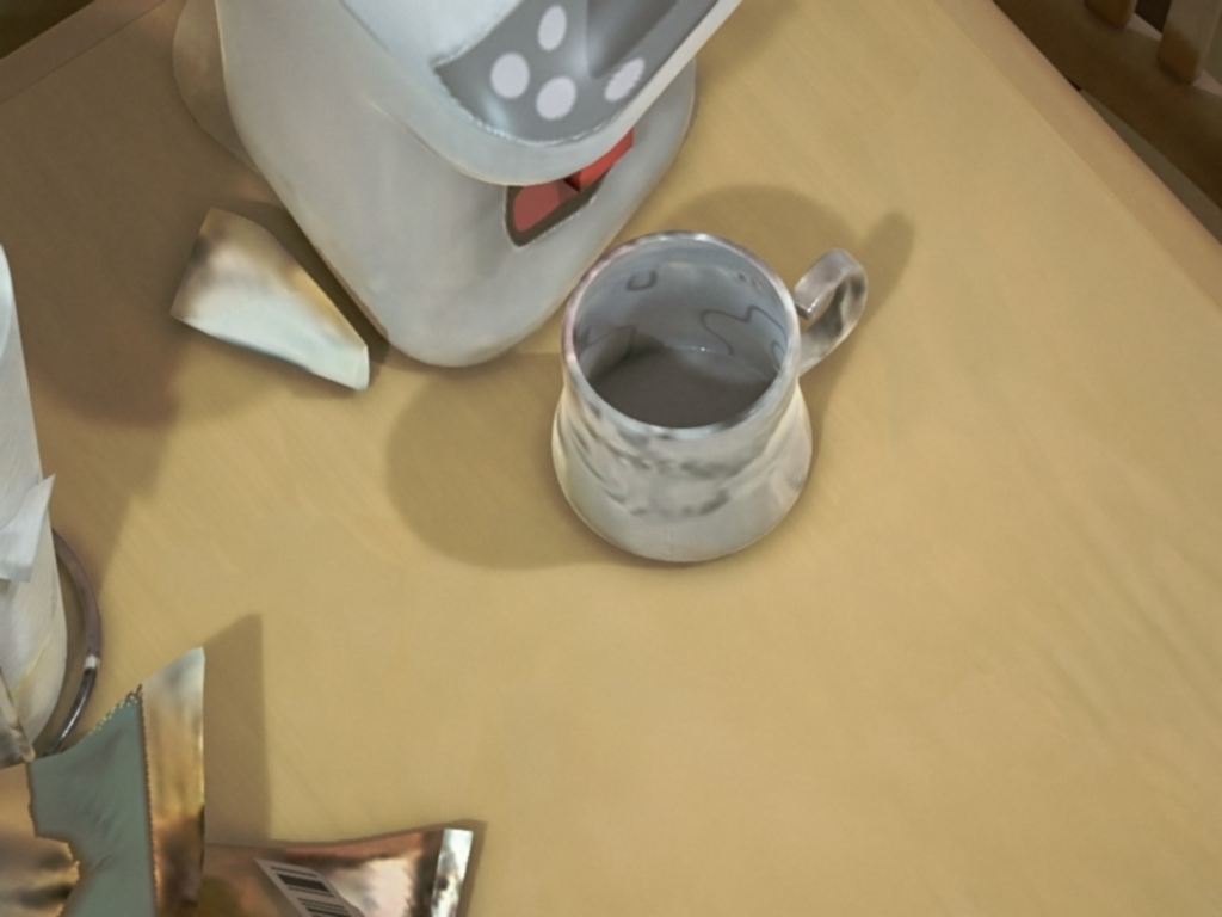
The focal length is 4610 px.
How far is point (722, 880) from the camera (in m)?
1.834
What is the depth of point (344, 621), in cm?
188.8
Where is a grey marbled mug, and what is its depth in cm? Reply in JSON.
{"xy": [689, 447], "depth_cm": 181.5}
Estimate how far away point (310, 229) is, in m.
1.953
